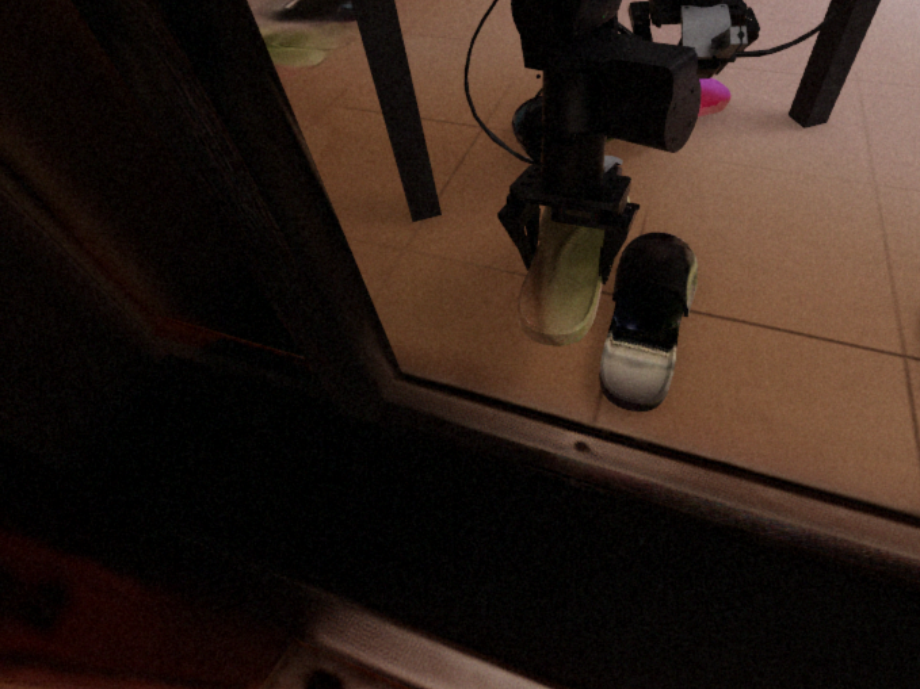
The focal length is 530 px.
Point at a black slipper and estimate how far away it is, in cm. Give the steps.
Location: (667, 264)
Opposite edges: (614, 313), (678, 329)
Size in pixels = √((678 − 614)² + (329 − 313)²) = 66 px
True size ≈ 7.2 cm
Distance from the camera = focal length × true size ÷ size in pixels = 530 × 7.2 ÷ 66 = 57.8 cm
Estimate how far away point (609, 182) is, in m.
0.493
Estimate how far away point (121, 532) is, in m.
0.244
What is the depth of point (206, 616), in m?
0.312
